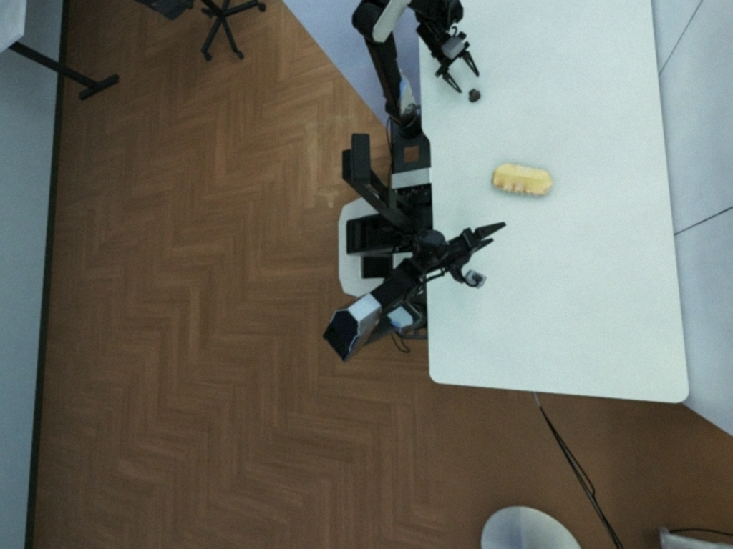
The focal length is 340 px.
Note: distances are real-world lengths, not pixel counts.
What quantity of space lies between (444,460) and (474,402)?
0.344 metres

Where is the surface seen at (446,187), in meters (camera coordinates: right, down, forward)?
(0.246, -0.268, 1.038)

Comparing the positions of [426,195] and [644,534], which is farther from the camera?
[644,534]

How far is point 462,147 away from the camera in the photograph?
1.026 m

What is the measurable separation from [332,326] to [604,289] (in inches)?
26.93

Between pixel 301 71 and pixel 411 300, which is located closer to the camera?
pixel 411 300

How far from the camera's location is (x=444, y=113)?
105.9 centimetres

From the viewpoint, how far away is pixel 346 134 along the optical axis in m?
2.106

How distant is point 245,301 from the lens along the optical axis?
236.6 centimetres

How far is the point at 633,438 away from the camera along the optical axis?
1390 millimetres

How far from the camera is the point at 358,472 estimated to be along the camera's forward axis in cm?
190.4

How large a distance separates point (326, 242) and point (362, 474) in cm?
135.9

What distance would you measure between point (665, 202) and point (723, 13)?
0.378 meters

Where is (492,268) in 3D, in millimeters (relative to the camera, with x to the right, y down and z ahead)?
(359, -17, 963)

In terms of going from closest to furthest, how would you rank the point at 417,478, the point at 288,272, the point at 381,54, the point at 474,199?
the point at 381,54 → the point at 474,199 → the point at 417,478 → the point at 288,272

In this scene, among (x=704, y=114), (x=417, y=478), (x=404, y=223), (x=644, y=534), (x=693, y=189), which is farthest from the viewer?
(x=417, y=478)

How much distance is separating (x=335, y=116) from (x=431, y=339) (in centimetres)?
169.7

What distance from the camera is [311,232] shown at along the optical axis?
2.164 metres

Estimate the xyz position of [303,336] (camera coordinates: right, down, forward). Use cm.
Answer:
(-40.1, 39.2, 213.3)

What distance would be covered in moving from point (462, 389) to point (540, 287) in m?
0.958

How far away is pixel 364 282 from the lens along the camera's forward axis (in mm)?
1686

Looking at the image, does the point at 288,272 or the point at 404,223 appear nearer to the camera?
the point at 404,223

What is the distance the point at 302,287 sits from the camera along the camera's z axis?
2164 millimetres
